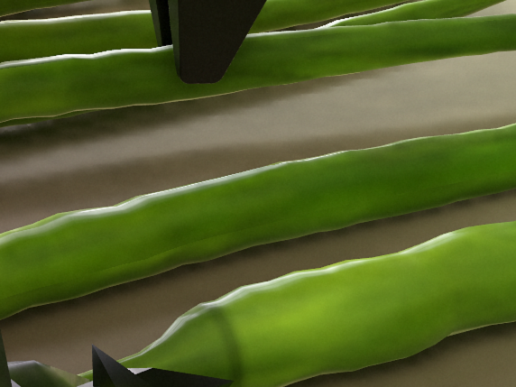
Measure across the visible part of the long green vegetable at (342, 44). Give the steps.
Real size: about 1.3 cm
Edges: (340, 26), (346, 74)
Size in the image = sqrt((346 - 340)^2 + (74 - 26)^2) = 48 px
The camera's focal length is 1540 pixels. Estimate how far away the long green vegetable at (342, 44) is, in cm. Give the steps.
Distance = focal length * real size / size in the image = 1540 * 1.3 / 48 = 41.7 cm
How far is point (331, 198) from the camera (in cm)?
33.7
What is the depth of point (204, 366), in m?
0.263
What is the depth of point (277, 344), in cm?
26.9
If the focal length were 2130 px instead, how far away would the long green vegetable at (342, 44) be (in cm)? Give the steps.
Distance = focal length * real size / size in the image = 2130 * 1.3 / 48 = 57.7 cm
